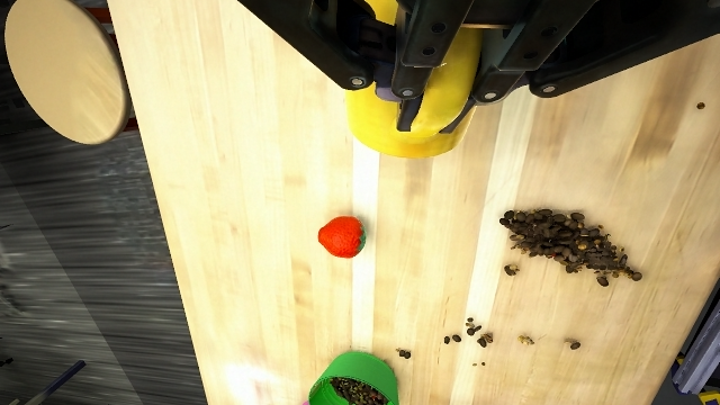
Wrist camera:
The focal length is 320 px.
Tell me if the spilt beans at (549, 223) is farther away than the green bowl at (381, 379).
no
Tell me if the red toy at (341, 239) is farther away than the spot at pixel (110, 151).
no
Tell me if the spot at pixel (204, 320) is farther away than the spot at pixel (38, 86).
no
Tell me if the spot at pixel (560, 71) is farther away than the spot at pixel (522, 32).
yes
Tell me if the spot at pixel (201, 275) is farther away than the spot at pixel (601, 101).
yes
